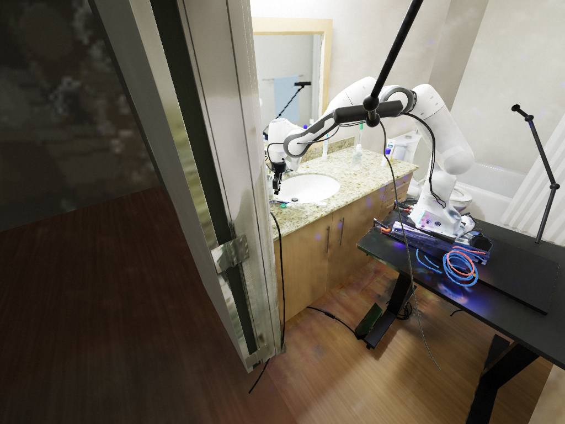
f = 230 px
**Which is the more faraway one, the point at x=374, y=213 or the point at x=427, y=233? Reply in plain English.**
Of the point at x=374, y=213 and the point at x=427, y=233, the camera is farther from the point at x=374, y=213.

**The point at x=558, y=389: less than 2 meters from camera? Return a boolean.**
True

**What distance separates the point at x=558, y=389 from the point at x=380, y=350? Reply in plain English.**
Straight-line distance, the point at x=558, y=389 to the point at x=380, y=350: 0.763 meters.

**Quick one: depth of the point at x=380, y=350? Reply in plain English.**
Along the camera's viewing axis, the point at x=380, y=350 is 1.390 meters out.

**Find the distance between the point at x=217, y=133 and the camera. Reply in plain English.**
The z-distance from the camera to the point at x=217, y=133 is 0.600 meters.

